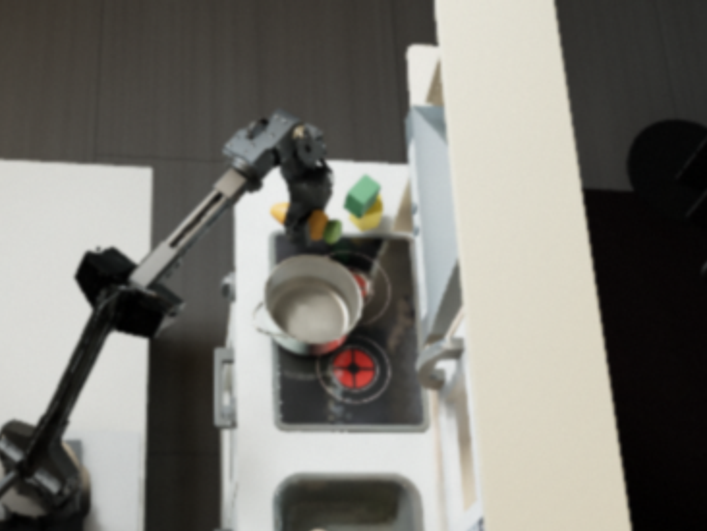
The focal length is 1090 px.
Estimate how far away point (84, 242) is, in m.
1.507
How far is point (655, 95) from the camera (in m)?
2.330
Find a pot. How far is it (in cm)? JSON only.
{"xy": [323, 286], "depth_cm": 139.0}
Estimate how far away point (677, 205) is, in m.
2.214
